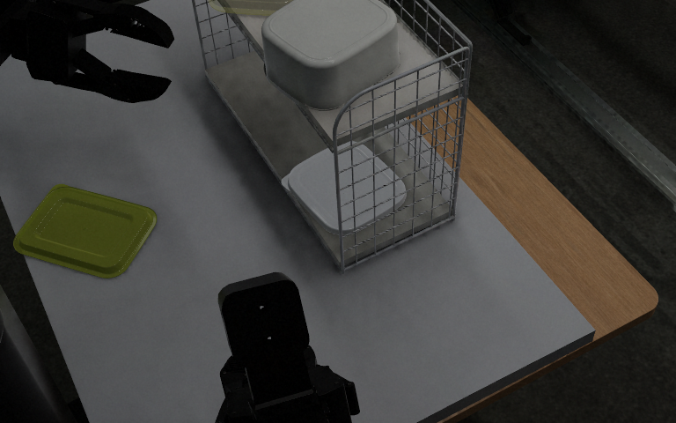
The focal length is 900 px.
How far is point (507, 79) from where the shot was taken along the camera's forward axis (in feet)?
7.101

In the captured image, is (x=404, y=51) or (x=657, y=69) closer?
(x=404, y=51)

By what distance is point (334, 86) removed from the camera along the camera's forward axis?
869 millimetres

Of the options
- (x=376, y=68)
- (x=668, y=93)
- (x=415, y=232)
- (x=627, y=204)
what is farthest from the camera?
(x=668, y=93)

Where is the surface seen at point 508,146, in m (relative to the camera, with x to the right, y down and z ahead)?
(0.217, -0.083, 1.149)

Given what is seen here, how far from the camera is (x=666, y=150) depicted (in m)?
1.984

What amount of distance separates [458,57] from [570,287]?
1312mm

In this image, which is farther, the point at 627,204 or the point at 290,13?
the point at 627,204

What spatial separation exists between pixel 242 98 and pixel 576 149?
41.32 inches

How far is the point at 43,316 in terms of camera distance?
1769 mm

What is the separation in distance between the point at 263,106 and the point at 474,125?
277 mm

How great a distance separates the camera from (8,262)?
6.120 feet

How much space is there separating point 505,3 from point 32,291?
1291 millimetres

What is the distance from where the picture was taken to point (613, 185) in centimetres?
192.3

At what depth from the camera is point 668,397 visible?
62.50 inches

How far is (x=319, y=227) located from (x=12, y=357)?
374mm

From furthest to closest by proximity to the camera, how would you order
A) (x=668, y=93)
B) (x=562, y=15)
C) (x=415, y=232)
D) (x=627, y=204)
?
(x=562, y=15)
(x=668, y=93)
(x=627, y=204)
(x=415, y=232)

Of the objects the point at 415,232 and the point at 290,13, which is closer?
the point at 290,13

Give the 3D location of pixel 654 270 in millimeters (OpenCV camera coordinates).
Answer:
(622, 117, 1770)

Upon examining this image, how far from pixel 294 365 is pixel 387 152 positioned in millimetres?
580

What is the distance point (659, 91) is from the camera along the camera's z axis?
2.111 metres

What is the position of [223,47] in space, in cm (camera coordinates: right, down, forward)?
(-15.5, -22.2, 121.7)

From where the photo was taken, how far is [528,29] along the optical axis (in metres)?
2.287
